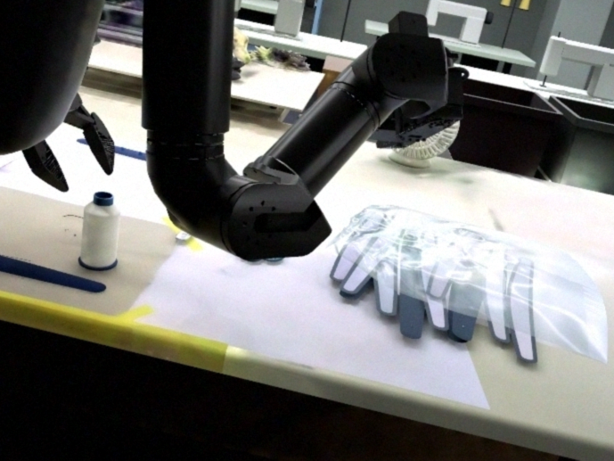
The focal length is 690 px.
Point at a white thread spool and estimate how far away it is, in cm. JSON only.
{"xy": [104, 254], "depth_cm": 102.6}
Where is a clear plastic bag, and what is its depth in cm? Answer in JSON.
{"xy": [551, 294], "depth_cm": 118.7}
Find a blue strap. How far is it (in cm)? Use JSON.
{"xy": [24, 270], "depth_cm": 98.9}
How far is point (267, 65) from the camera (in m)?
2.347
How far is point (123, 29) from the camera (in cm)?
223.9
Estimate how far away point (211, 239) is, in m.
0.675
